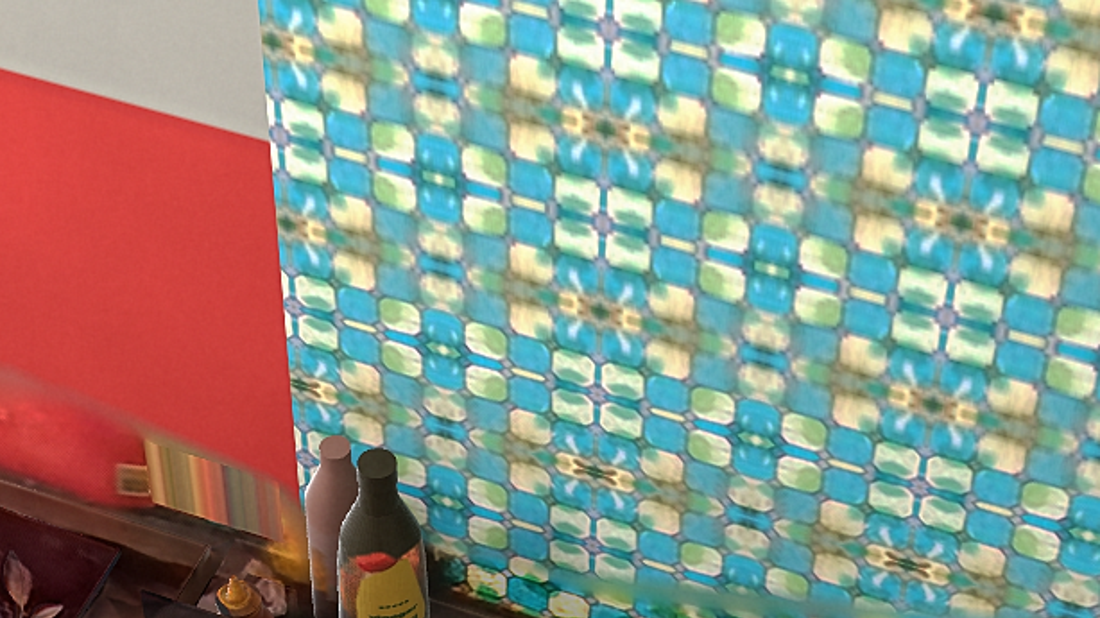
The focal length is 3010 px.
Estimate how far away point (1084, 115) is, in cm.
210.2
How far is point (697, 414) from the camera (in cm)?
249.4
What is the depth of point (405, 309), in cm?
254.4
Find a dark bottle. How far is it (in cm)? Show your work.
Location: (366, 563)
Opposite edges: (338, 589), (428, 583)
Span in pixels = √((428 - 338)² + (589 - 583)²) = 90 px
Real span ≈ 7.8 cm
Distance from the camera = focal length · real span / span in pixels = 3010 · 7.8 / 90 = 260.9 cm
